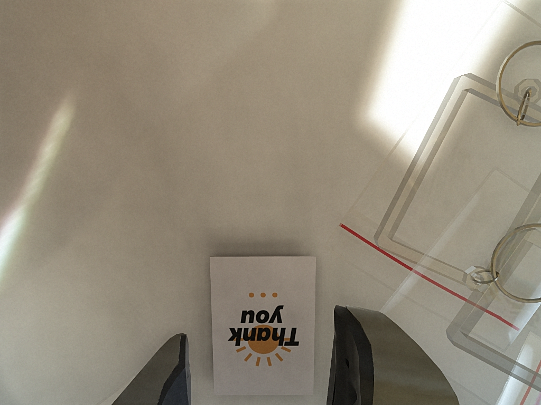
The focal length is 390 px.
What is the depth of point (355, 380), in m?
0.088
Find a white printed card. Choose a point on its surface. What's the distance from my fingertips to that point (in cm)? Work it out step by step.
Where the fingertips would meet: pixel (257, 344), depth: about 12.5 cm
White printed card: pixel (244, 356), depth: about 13.9 cm
Ahead = object depth - fingertip depth = 13.9 - 12.5 = 1.4 cm
Right of the fingertips: about -0.5 cm
Down from the fingertips: about 0.9 cm
Distance = sqrt(ahead^2 + right^2 + down^2) = sqrt(1.4^2 + (-0.5)^2 + 0.9^2) = 1.7 cm
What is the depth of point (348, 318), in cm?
9.2
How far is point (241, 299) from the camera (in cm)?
13.5
